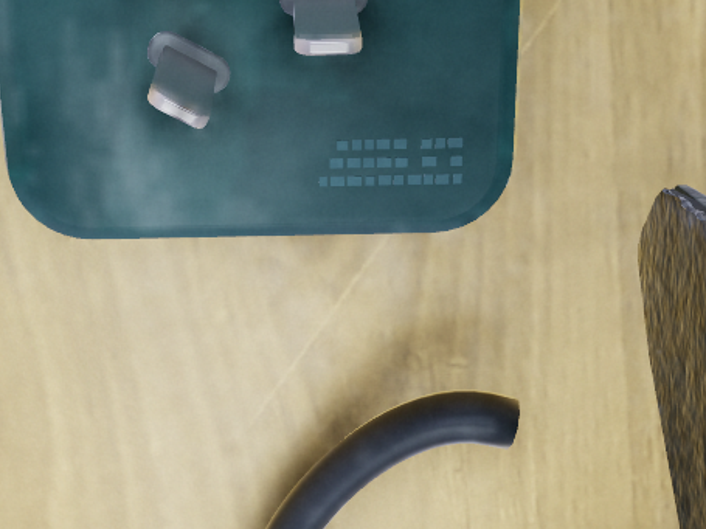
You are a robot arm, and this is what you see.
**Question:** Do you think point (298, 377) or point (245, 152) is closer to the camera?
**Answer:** Going with point (245, 152).

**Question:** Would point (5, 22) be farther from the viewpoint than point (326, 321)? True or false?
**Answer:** False.

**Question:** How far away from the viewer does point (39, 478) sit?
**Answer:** I'd estimate 23 cm.

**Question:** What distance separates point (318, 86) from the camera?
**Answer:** Close to 15 cm.

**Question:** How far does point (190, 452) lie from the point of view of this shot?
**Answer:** Its depth is about 23 cm.

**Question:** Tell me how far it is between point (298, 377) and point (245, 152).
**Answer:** I get 8 cm.

